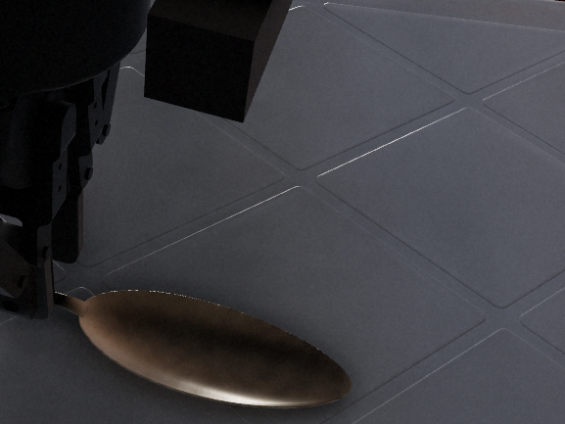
(1) Say the depth of the metal spoon seen at (290, 368). (Unit: centimeters) Answer in JSON.
Solution: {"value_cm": 38.6}
(2) Say the depth of pixel (249, 414). (Unit: centimeters) Answer in JSON.
Solution: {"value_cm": 37.6}
(3) Say the depth of pixel (188, 233). (Unit: centimeters) Answer in JSON.
Solution: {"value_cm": 43.1}
(4) Say the depth of pixel (529, 404). (Unit: centimeters) Answer in JSON.
Solution: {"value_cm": 39.7}
(5) Say the depth of pixel (77, 306). (Unit: centimeters) Answer in JSON.
Solution: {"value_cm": 38.4}
(6) Say the depth of pixel (420, 67). (Unit: centimeters) Answer in JSON.
Solution: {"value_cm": 53.3}
